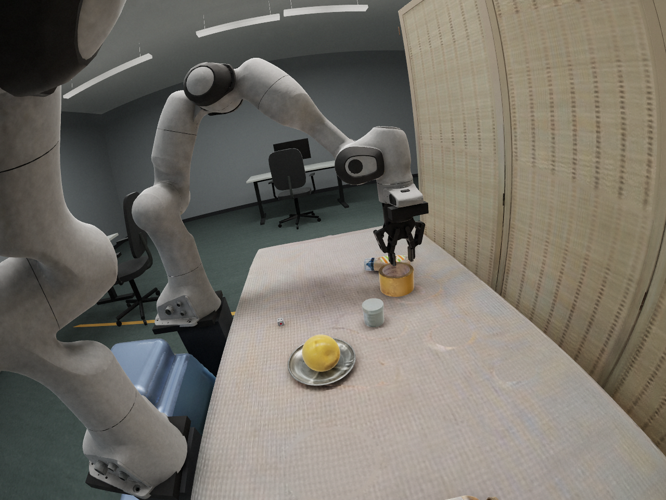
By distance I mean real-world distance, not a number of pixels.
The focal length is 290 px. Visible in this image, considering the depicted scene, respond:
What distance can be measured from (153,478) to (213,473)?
0.099 meters

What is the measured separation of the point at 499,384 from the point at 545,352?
13.8 centimetres

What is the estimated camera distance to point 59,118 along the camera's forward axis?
5.61 inches

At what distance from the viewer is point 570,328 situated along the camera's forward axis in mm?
537

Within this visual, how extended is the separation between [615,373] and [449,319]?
1.506 feet

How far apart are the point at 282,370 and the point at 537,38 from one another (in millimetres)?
939

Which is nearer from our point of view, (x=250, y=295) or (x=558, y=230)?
(x=558, y=230)

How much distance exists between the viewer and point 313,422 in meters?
0.421

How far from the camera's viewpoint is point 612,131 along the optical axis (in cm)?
33.2

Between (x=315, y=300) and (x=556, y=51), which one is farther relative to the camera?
(x=315, y=300)

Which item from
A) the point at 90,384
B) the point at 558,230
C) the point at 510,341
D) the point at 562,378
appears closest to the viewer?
the point at 90,384

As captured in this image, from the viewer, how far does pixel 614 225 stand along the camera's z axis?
0.382m

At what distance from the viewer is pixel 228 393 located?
0.496 meters

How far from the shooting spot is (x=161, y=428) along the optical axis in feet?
1.086

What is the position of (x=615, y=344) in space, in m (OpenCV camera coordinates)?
(0.631, 0.211, 0.393)

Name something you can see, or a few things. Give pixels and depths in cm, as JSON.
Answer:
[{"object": "yellow pear", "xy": [320, 352], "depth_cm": 49.8}]

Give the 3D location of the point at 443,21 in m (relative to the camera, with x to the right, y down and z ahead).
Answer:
(0.357, -0.741, 0.677)

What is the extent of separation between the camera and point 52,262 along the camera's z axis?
0.605ft
